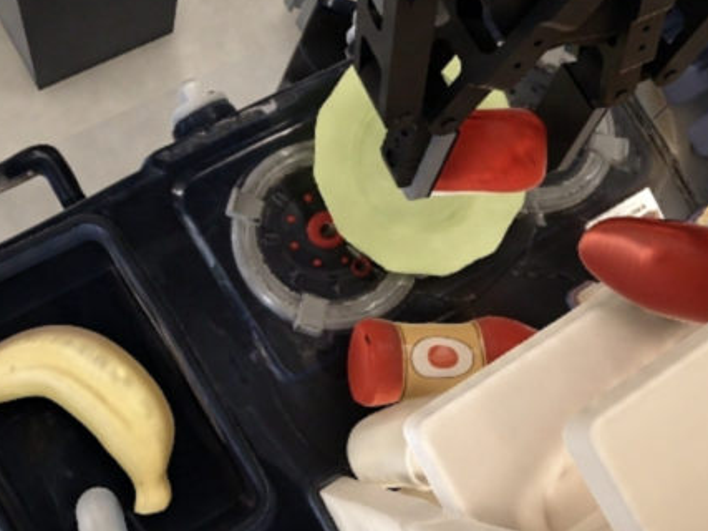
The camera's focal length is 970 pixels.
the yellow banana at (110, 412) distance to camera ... 15 inches
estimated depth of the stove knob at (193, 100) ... 16 inches
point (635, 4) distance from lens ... 11 inches
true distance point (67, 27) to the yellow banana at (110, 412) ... 21 inches
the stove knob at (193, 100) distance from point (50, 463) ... 6 inches
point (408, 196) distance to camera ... 13 inches
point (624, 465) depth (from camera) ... 6 inches
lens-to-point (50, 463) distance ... 16 inches
